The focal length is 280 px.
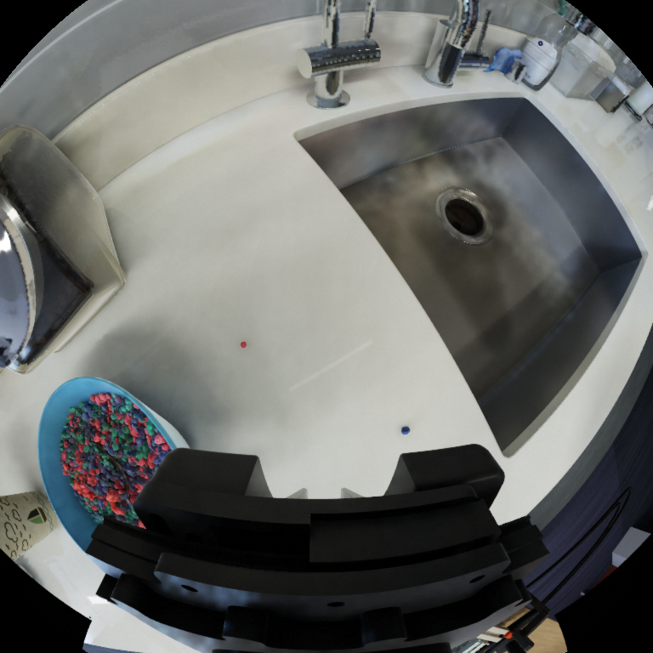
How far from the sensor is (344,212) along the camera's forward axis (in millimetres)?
241

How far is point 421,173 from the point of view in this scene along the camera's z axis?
43.1 cm

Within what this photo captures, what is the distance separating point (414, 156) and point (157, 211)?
17.03 inches

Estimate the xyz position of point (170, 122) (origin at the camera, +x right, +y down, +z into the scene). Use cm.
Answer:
(-18.7, -24.4, 23.3)

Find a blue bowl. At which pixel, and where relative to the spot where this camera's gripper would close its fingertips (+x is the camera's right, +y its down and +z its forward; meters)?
[48, 430], offset (-0.238, -0.006, 0.002)

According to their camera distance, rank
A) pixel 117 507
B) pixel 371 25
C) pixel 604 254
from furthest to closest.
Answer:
1. pixel 604 254
2. pixel 371 25
3. pixel 117 507

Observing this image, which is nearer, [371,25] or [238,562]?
[238,562]

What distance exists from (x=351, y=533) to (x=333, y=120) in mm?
366

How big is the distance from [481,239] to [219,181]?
41.7 cm

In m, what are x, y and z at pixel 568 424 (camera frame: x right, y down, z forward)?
(0.264, 0.107, 0.210)

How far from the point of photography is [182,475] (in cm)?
4.1

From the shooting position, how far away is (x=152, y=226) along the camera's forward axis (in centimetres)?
23.6

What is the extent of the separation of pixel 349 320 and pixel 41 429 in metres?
0.290

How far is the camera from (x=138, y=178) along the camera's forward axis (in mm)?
248

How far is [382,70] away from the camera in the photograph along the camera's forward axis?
0.294 m

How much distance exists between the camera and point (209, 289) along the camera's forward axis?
0.225 metres

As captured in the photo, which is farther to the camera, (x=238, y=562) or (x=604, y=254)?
(x=604, y=254)

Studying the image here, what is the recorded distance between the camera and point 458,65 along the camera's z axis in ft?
0.812
